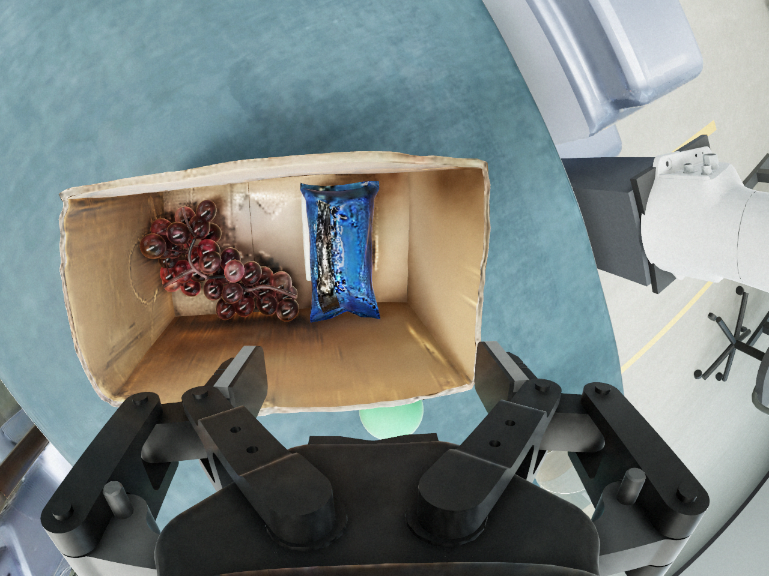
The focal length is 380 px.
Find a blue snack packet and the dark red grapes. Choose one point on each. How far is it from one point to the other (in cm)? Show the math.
Blue snack packet: pixel (328, 230), depth ≈ 27.2 cm
Dark red grapes: pixel (228, 268), depth ≈ 27.4 cm
Gap across the image ≈ 8.4 cm
Depth gap = 27.4 - 27.2 = 0.2 cm
Straight-line distance = sqrt(gap across the image^2 + depth gap^2) = sqrt(8.4^2 + 0.2^2) = 8.4 cm
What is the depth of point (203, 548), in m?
0.05
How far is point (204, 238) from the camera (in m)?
0.29
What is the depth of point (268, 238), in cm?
31.9
